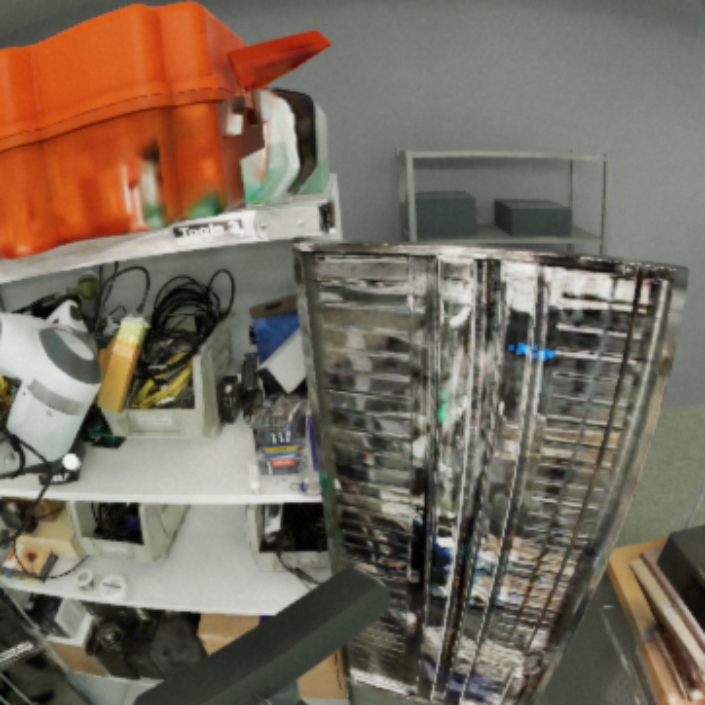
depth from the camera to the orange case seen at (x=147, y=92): 38.6 cm.
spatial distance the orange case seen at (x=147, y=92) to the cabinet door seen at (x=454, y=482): 54.8 cm.
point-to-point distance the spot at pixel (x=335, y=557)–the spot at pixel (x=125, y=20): 77.1 cm.
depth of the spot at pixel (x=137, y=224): 45.3 cm.
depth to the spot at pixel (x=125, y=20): 35.9 cm.
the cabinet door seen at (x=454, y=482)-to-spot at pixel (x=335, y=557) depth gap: 15.0 cm.
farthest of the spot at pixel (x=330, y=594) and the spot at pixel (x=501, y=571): The spot at pixel (x=501, y=571).
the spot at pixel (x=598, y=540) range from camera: 54.4 cm.
